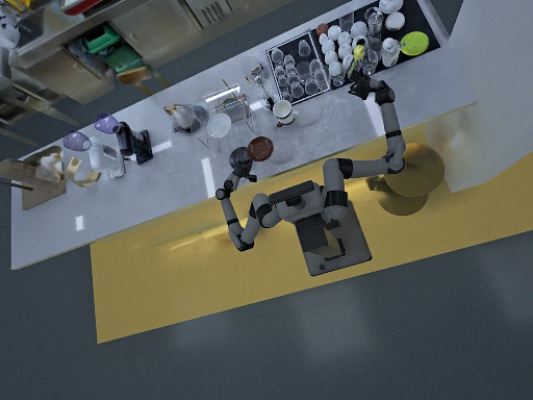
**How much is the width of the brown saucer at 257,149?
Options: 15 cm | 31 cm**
15 cm

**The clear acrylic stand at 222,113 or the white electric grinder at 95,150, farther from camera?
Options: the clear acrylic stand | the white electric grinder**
the white electric grinder

